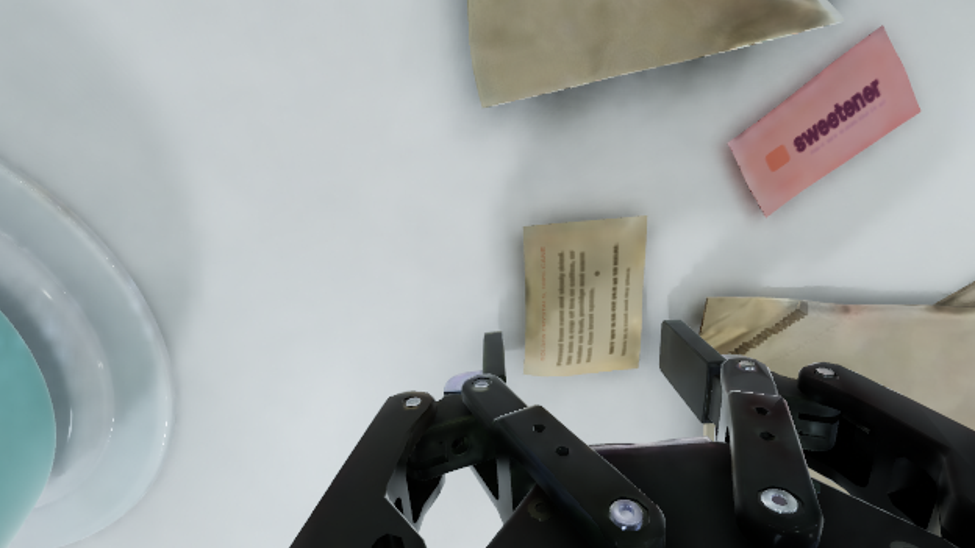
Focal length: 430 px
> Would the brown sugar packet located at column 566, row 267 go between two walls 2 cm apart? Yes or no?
no
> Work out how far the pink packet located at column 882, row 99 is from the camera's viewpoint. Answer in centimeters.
The camera is separated from the pink packet located at column 882, row 99 by 14.9 cm.
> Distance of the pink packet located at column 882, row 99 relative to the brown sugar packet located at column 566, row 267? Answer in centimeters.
The distance from the brown sugar packet located at column 566, row 267 to the pink packet located at column 882, row 99 is 12.4 cm.
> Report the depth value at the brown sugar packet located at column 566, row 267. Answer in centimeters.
In camera coordinates, the brown sugar packet located at column 566, row 267 has a depth of 15.8 cm.
